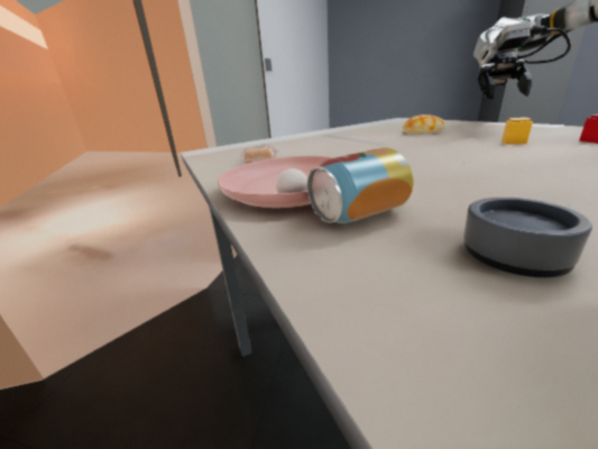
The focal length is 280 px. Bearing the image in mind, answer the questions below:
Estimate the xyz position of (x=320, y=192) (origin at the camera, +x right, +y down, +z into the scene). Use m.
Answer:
(0.019, -0.032, 0.280)

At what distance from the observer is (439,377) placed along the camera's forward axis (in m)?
0.137

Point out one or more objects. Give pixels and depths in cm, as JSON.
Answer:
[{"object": "drink can", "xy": [329, 198], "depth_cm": 27.1}, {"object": "yellow block", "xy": [518, 126], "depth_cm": 53.6}, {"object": "oval yellow baked good", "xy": [416, 121], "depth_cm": 71.8}]

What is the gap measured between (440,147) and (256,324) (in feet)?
3.341

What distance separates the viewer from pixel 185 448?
0.811 metres

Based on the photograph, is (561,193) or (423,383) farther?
(561,193)

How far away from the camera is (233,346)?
1142mm

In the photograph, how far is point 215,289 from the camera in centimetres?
149.0

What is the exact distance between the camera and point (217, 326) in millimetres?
1246

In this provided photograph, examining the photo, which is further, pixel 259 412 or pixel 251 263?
pixel 259 412

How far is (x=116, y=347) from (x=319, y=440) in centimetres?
92.1

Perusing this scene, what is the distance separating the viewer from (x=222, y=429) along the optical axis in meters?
0.857

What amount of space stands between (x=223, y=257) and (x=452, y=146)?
68.7 centimetres

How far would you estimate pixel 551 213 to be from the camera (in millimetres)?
219

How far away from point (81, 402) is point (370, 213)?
4.125 ft

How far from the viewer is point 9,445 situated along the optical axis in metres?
0.825

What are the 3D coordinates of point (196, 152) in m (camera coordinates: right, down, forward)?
(-0.288, -0.201, 0.758)

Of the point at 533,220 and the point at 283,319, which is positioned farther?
the point at 533,220
